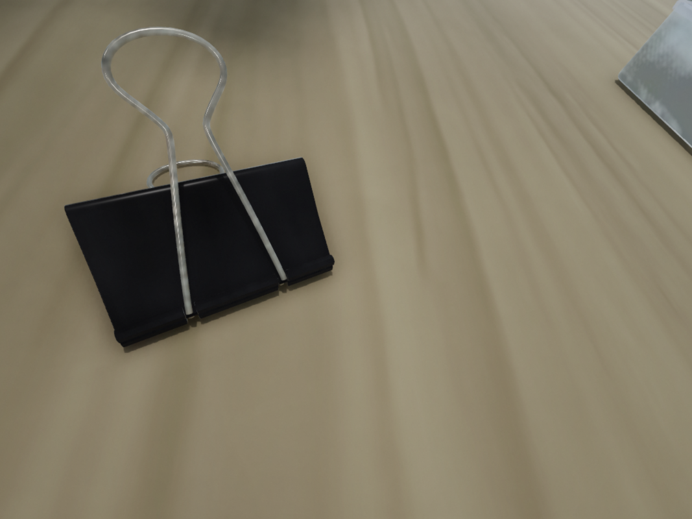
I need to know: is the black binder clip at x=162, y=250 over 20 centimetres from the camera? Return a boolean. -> false
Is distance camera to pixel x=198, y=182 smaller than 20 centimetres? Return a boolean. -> true
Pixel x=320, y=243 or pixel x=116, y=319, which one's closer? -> pixel x=116, y=319
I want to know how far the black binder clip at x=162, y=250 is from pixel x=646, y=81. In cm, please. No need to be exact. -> 26 centimetres
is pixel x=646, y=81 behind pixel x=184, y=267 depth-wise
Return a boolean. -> true
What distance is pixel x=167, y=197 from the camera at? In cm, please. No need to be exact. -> 7 centimetres
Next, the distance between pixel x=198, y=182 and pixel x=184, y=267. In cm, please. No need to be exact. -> 2 centimetres
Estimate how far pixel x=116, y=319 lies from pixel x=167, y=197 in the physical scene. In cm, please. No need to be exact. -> 3 centimetres
